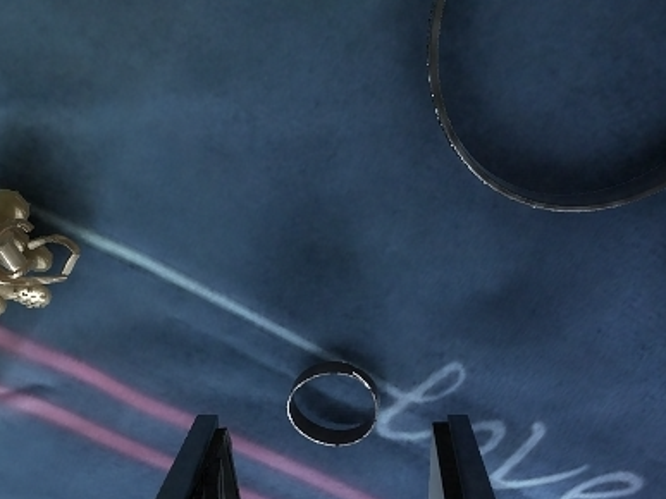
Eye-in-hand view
Please tell me the depth of the dark metal ring at (305, 424) as seen from the camera. Report lengths in mm.
=> approx. 133 millimetres
How far do you reckon the surface at (6, 234) is from the dark metal ring at (305, 424) in mm?
=> approx. 72 millimetres
The surface at (317, 389) closer than 200 millimetres to the lens?
=> yes
distance camera the surface at (6, 234)
Report lengths in mm.
=> approx. 109 millimetres
